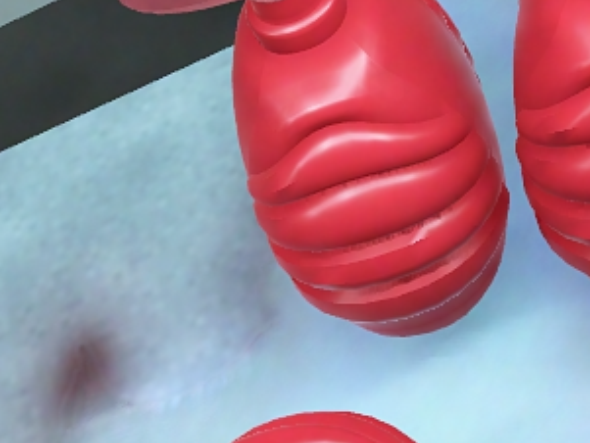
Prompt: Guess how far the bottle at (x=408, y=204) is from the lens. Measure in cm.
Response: 38.6 cm

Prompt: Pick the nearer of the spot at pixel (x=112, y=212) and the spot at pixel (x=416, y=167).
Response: the spot at pixel (x=416, y=167)

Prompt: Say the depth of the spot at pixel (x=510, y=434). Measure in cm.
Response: 43.2 cm

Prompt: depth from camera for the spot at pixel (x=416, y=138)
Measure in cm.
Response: 38.3 cm

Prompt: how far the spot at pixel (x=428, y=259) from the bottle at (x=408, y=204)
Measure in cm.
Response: 2.2 cm

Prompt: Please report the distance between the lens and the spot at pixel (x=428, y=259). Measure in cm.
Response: 39.7 cm

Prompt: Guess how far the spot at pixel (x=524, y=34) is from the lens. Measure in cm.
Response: 38.2 cm

